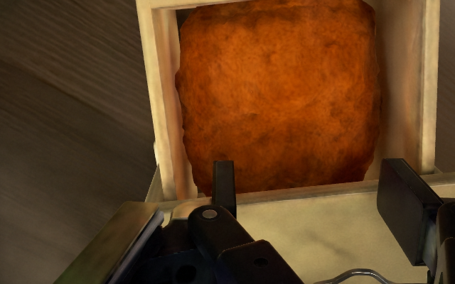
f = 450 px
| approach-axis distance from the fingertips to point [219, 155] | 0.04 m |
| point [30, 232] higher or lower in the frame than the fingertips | lower |
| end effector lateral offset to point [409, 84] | 0.05 m to the right |
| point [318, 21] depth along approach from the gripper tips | 0.05 m |
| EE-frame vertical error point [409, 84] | 0.03 m up |
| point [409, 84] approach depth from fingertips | 0.03 m |
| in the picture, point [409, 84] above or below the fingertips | above |
